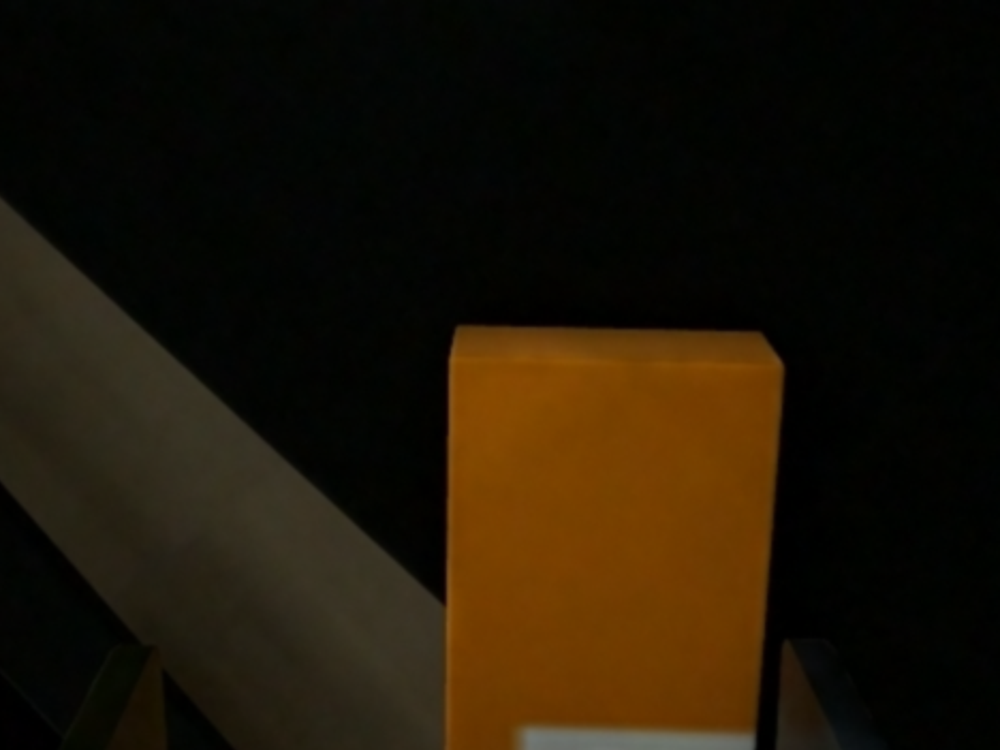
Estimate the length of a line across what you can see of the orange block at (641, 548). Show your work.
Actual span: about 5.2 cm
Opposite edges: (446, 546), (771, 550)
Span in the image = sqrt((771 - 446)^2 + (550 - 546)^2) = 325 px
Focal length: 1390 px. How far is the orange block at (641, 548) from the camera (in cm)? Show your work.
Depth = focal length * actual span / span in the image = 1390 * 5.2 / 325 = 22.2 cm
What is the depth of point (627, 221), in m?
0.231
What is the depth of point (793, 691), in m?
0.185
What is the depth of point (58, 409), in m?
0.678
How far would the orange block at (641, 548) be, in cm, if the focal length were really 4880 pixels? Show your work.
Depth = focal length * actual span / span in the image = 4880 * 5.2 / 325 = 78.1 cm
